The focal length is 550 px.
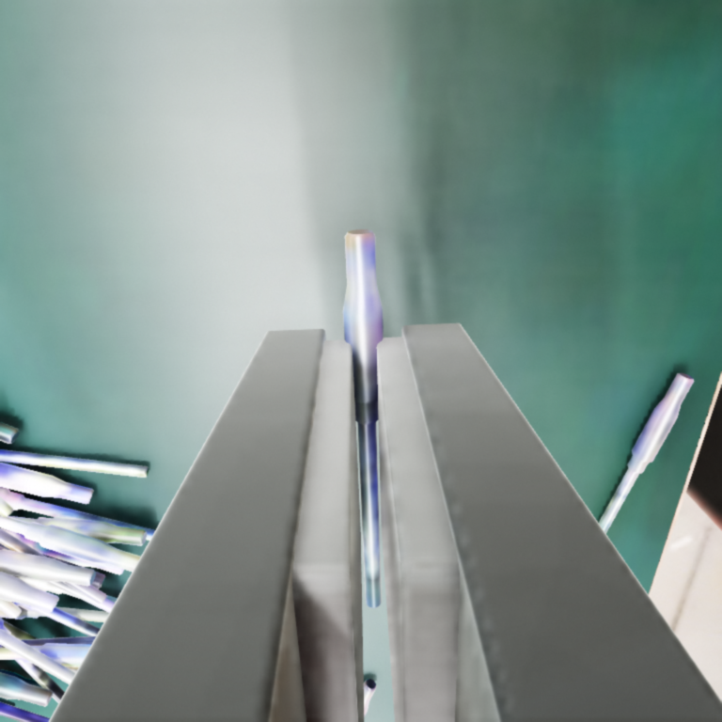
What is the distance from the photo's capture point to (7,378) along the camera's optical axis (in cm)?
10.5

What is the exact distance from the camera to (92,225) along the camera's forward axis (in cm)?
9.4

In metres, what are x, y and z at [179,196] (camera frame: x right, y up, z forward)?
(-0.030, 0.027, 0.093)

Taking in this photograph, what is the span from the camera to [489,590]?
0.026 meters

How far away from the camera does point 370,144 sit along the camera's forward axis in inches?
3.54

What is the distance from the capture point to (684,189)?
93 mm

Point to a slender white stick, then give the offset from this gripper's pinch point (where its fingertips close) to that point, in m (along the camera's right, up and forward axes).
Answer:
(24, 567), offset (-0.066, -0.030, 0.040)

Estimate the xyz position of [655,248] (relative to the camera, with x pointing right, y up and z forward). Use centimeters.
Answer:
(5.2, 2.0, 9.7)

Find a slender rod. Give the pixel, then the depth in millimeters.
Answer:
[367,333], 58 millimeters

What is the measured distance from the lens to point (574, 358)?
0.344ft

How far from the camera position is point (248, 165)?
9.1cm

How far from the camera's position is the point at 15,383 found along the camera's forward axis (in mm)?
105

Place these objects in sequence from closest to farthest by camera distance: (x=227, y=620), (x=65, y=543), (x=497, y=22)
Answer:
1. (x=227, y=620)
2. (x=497, y=22)
3. (x=65, y=543)

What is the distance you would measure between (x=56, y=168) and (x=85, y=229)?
0.034ft

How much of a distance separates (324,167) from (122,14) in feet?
0.120

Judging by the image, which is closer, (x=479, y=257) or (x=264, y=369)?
(x=264, y=369)

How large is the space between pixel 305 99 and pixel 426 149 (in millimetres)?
21

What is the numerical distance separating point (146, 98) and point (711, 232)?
0.318 feet

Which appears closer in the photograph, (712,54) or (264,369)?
(264,369)
